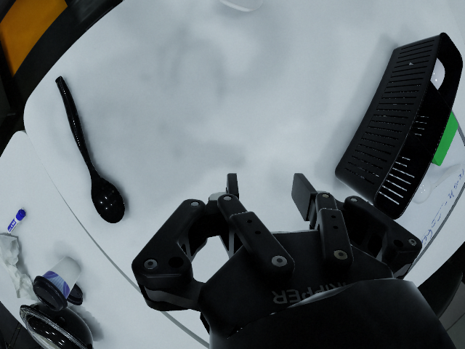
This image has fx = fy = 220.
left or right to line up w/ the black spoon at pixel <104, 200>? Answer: left
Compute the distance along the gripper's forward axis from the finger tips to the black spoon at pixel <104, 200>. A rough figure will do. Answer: 5 in
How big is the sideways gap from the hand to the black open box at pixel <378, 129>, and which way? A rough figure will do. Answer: 7 in right
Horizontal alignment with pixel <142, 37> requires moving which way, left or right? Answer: left
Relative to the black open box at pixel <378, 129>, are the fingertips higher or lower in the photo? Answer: lower
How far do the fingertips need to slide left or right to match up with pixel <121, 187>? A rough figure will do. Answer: 7 in left
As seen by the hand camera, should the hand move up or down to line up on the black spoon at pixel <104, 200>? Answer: down
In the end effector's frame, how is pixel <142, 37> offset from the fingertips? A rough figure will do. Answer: 6 in left; 6 in up; 6 in forward
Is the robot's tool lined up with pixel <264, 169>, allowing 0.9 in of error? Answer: no
